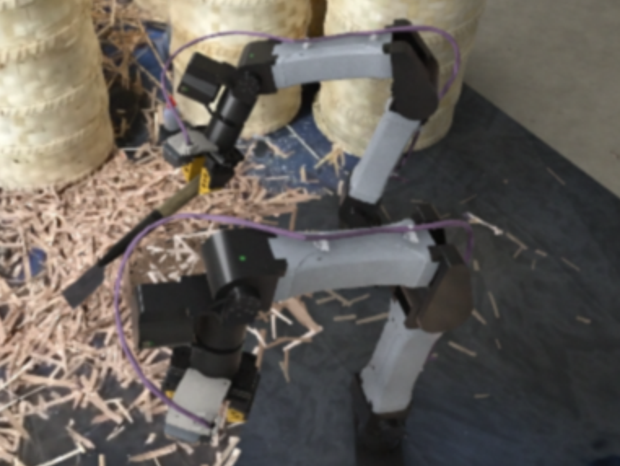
<question>Looking at this photo, would you say pixel (415, 341) is nearer to the camera than the woven bamboo basket seen at (57, 105)? Answer yes or no.</question>
<answer>Yes</answer>
<question>the depth at the wooden handled knife seen at (186, 194)? Answer in metres.</question>
<answer>1.27</answer>
<question>How much more distant from the viewpoint is pixel (152, 215) than pixel (178, 393)? Answer in metres.</question>
<answer>0.44</answer>
<question>I need to know: is pixel (75, 333) nearer the camera than pixel (492, 5) is? Answer yes or no.</question>
<answer>Yes</answer>
<question>Find the depth of pixel (500, 341). Answer in metres.</question>
<answer>1.32</answer>
<question>How far off is the woven bamboo basket seen at (57, 105) from pixel (415, 341)? Answer in metres.</question>
<answer>0.80</answer>
<question>Estimate depth: pixel (529, 329). Answer in metres.</question>
<answer>1.35</answer>
